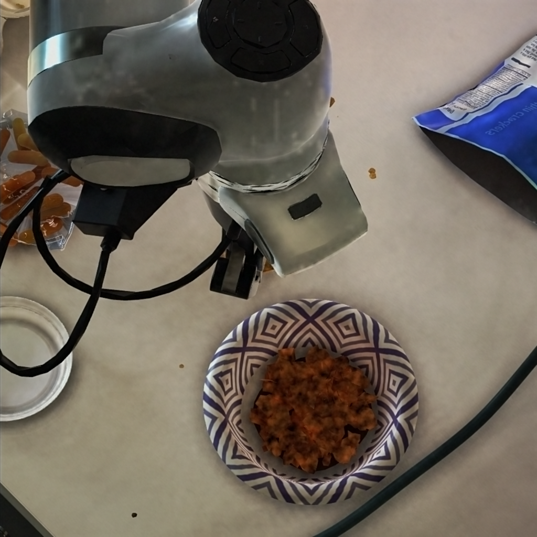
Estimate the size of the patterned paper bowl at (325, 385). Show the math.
True size: about 14.8 cm
Edge pixels: (203, 401), (418, 401)
Size in pixels = 418 - 203 = 215 px
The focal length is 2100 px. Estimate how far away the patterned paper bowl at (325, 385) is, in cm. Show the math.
Depth = focal length * true size / size in pixels = 2100 * 14.8 / 215 = 144.6 cm
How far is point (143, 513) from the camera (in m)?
1.453
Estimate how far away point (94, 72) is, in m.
1.190
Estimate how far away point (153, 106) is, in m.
1.189
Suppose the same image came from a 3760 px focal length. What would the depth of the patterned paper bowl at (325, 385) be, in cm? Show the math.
Depth = focal length * true size / size in pixels = 3760 * 14.8 / 215 = 258.8 cm
